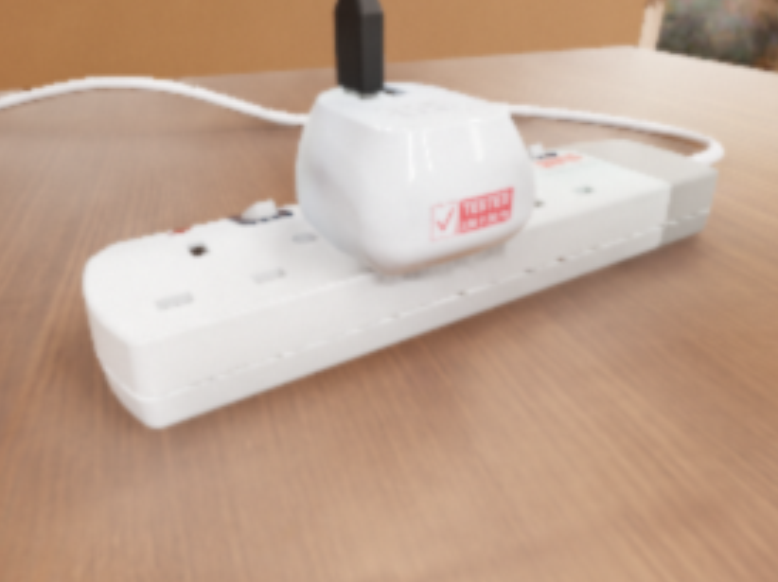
Estimate how far from the lens the white power strip at <160, 319> is.
[1] 12 centimetres [2] 18 centimetres
Answer: [1] 12 centimetres
Estimate how far from the lens the white charger plug at <387, 191> is.
[1] 21 centimetres [2] 7 centimetres [3] 34 centimetres [4] 12 centimetres
Answer: [4] 12 centimetres
Estimate how far from the lens the black usb plug at <350, 18> is.
[1] 29 centimetres [2] 14 centimetres
Answer: [2] 14 centimetres
Please work out how wide the white charger plug at <387, 191> is.
[1] 7 centimetres [2] 20 centimetres [3] 4 centimetres [4] 11 centimetres
Answer: [1] 7 centimetres
